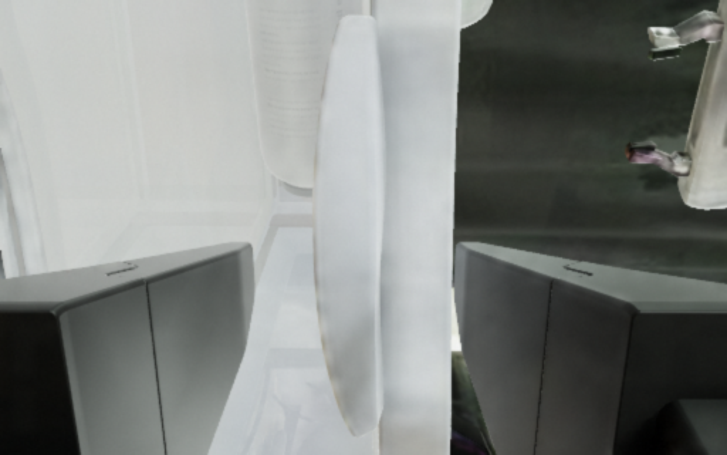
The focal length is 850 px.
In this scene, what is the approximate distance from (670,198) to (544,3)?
0.507m

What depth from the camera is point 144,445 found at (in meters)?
0.096

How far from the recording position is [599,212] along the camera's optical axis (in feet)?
5.312

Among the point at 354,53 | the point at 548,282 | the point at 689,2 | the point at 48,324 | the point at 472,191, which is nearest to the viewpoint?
the point at 48,324

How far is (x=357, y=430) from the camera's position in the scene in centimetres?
17.1

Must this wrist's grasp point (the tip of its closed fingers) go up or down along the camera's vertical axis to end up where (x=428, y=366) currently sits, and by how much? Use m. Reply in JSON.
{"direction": "down", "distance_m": 0.023}

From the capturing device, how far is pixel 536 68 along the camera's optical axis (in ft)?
4.502

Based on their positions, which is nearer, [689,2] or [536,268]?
[536,268]

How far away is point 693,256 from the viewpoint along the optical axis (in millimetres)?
1748

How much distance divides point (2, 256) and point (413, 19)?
0.098m

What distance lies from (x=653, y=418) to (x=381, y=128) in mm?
88

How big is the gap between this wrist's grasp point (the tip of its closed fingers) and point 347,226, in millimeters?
7

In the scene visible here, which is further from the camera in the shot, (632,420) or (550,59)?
(550,59)

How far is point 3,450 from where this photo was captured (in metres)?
0.079

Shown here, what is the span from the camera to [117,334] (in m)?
0.087

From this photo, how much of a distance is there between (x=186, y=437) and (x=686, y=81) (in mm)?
1397

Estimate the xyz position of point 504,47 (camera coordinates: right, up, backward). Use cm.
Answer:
(22.3, 28.4, -134.5)

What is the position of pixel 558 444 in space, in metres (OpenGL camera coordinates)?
(0.022, -0.024, -0.094)

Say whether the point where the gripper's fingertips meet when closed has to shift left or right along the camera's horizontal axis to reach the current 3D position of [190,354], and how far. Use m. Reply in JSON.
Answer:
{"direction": "left", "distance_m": 0.021}

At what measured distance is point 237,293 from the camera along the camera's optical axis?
0.432 ft

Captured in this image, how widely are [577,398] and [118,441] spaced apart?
0.048 meters

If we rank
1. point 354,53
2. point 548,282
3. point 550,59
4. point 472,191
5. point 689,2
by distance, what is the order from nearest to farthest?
point 548,282
point 354,53
point 689,2
point 550,59
point 472,191

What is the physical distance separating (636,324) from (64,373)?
0.051 meters

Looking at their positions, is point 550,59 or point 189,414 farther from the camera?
point 550,59

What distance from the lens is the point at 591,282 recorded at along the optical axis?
9.0 cm

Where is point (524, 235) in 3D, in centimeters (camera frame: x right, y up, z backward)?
(32.6, -1.6, -172.2)

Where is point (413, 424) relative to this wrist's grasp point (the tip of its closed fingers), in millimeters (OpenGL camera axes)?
(12, -35, -32)
